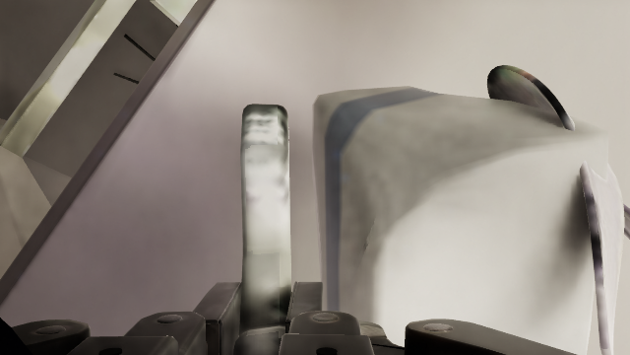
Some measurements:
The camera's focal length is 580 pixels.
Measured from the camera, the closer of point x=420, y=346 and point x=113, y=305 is point x=420, y=346.
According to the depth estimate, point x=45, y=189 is 954 mm from the camera.
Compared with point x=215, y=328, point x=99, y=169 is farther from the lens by 164 mm.
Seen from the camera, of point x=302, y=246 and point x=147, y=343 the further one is point x=302, y=246.
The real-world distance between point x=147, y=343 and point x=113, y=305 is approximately 233 mm.
